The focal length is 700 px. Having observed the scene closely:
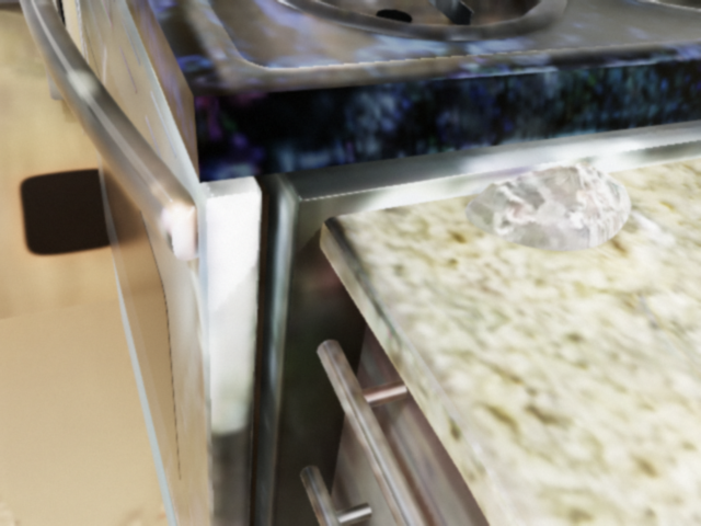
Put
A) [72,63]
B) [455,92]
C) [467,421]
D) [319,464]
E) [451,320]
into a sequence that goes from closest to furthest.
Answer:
1. [467,421]
2. [451,320]
3. [455,92]
4. [72,63]
5. [319,464]

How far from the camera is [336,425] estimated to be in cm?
44.5

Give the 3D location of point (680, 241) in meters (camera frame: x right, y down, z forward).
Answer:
(0.161, -0.010, 0.343)

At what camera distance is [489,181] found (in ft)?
1.158

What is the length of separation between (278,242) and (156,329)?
325 millimetres

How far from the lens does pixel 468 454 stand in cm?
24.2

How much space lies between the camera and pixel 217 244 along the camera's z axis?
338mm

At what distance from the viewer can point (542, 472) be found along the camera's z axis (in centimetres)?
23.4

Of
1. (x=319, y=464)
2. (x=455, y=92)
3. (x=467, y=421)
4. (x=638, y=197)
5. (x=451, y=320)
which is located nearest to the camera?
(x=467, y=421)

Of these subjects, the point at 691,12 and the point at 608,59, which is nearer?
the point at 608,59

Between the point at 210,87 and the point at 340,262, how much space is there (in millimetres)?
93

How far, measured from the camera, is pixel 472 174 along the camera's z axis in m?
0.347

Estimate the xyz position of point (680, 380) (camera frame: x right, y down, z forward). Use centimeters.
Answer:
(12.8, 4.6, 27.2)

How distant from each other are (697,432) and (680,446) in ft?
0.036

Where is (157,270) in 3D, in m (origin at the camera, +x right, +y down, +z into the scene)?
(-0.149, 0.005, 0.542)

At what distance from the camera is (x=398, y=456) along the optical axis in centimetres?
37.8

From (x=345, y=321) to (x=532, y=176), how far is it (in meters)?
0.124

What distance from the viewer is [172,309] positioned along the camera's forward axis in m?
0.497

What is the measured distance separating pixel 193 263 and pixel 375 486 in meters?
0.166

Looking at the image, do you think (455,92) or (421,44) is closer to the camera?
(455,92)

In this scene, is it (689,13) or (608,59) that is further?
(689,13)

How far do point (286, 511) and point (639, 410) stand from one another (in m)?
0.302

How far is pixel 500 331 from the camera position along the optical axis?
0.282 m
